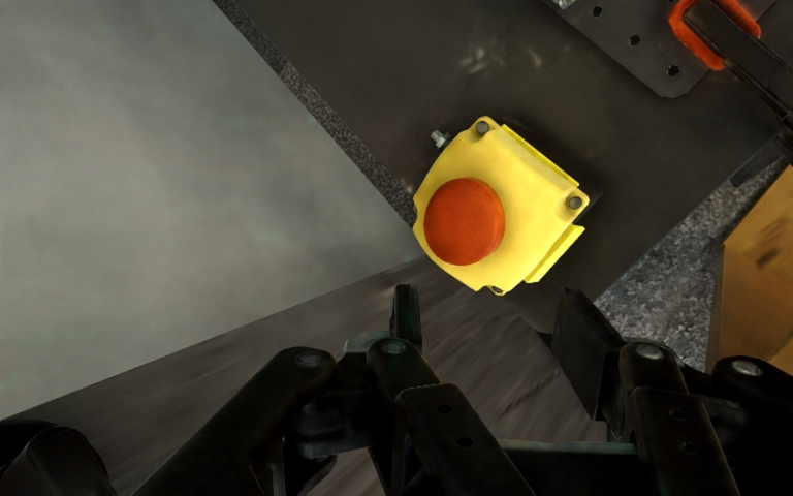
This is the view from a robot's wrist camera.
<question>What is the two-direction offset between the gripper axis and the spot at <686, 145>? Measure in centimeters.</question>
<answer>right: 12.7 centimeters / up: 3.0 centimeters</answer>
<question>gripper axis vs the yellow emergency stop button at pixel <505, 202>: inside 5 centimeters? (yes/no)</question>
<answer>yes</answer>
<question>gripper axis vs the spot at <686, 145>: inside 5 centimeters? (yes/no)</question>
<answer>no</answer>
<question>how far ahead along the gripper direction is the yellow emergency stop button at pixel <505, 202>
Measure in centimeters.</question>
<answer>roughly 10.5 centimeters</answer>
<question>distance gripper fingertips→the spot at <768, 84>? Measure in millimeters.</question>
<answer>roughly 172 millimeters</answer>
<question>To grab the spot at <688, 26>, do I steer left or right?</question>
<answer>right</answer>
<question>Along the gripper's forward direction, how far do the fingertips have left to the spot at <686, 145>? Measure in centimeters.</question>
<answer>roughly 13.8 centimeters</answer>
